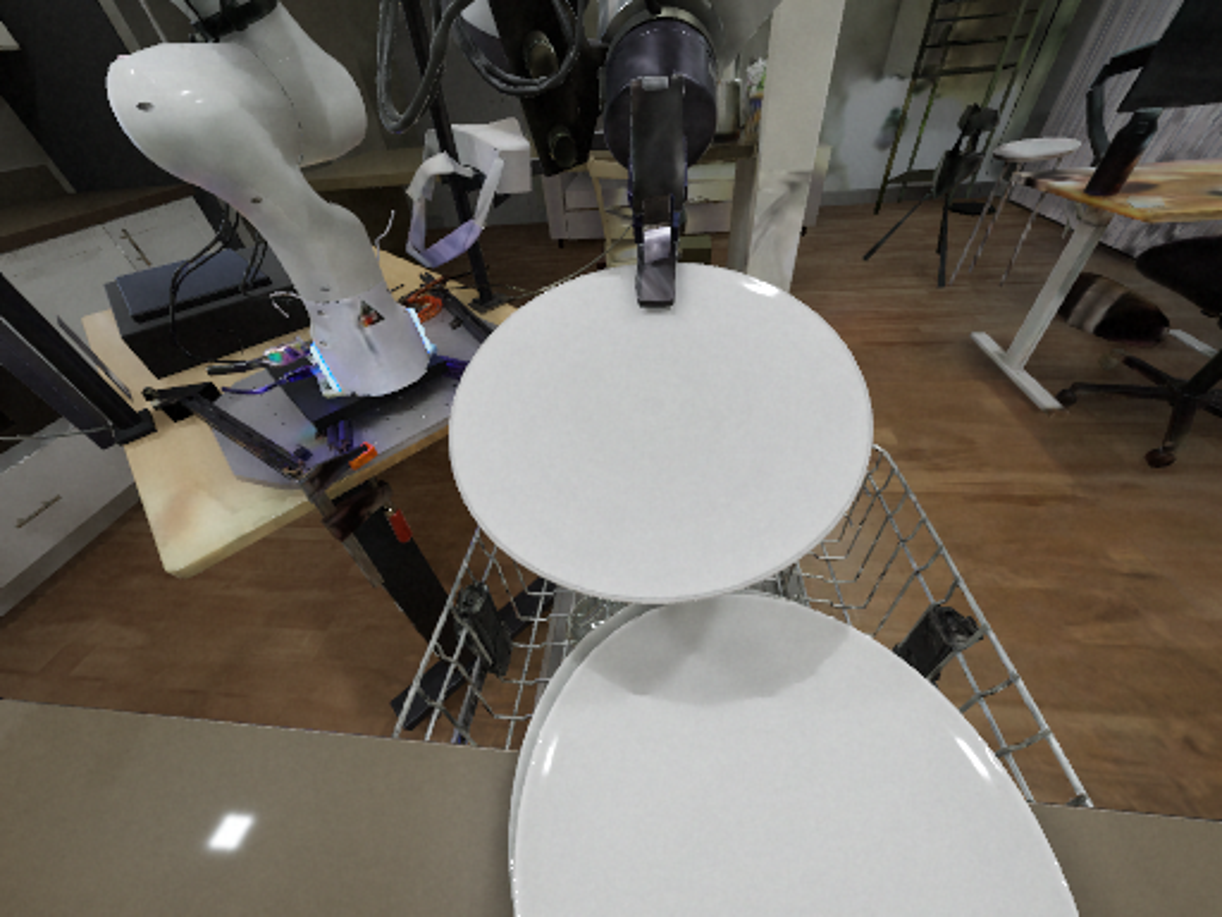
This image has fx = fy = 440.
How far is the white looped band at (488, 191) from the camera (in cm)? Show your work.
Physical size ≈ 23.4 cm
Opposite edges: (408, 195), (532, 189)
Size in the image = √((532 - 408)² + (195 - 189)²) = 124 px
Depth = focal length · physical size / size in the image = 440 · 23.4 / 124 = 83.0 cm
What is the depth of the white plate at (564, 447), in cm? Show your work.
Physical size ≈ 19.7 cm
Opposite edges: (448, 433), (872, 433)
Size in the image = 872 - 448 = 424 px
Depth = focal length · physical size / size in the image = 440 · 19.7 / 424 = 20.4 cm
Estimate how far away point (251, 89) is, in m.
0.438
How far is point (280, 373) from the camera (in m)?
0.728
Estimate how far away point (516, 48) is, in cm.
27.4
